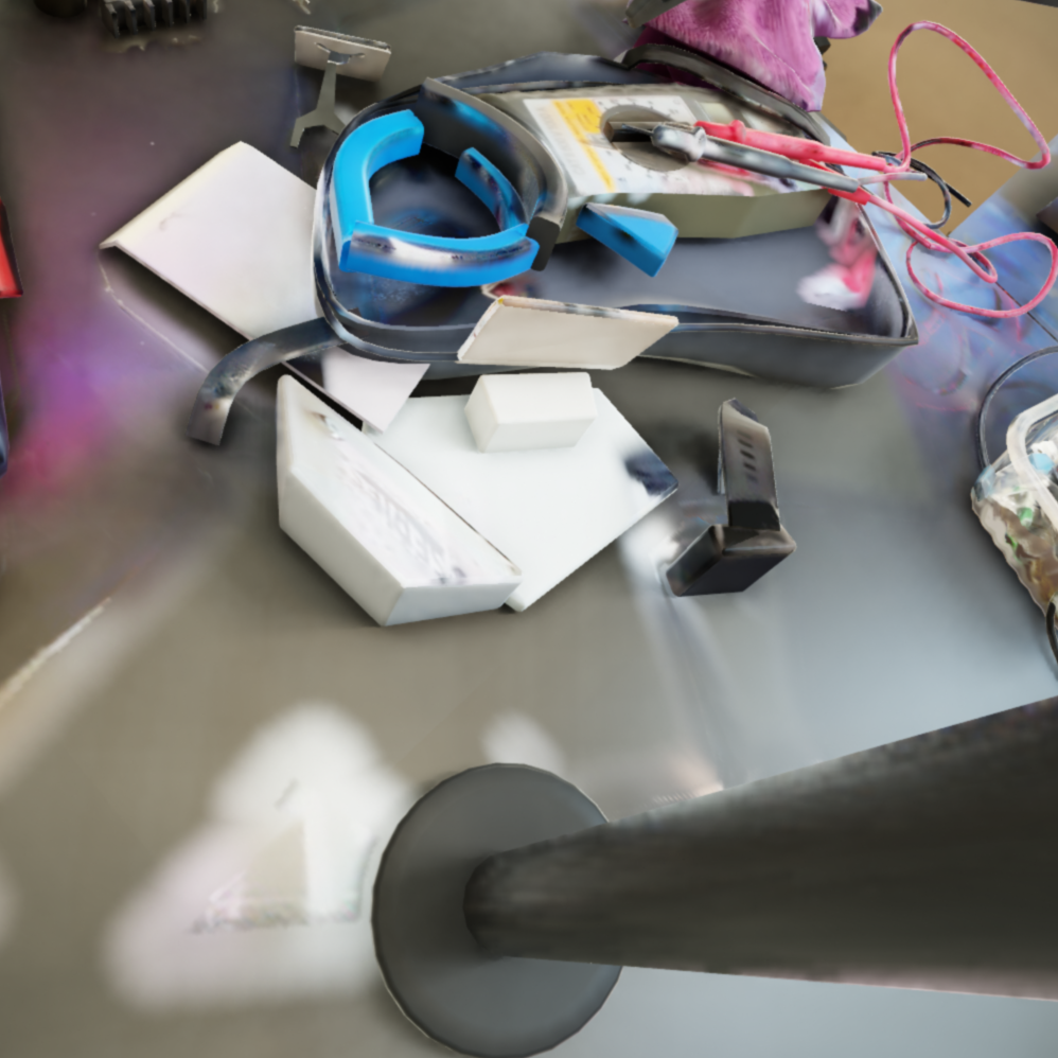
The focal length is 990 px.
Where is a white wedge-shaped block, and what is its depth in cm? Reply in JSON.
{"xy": [359, 499], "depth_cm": 33.0}
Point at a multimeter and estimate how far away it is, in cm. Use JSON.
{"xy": [711, 172], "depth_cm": 43.1}
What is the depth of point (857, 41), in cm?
187.6
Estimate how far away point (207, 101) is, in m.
0.444
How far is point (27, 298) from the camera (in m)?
0.379
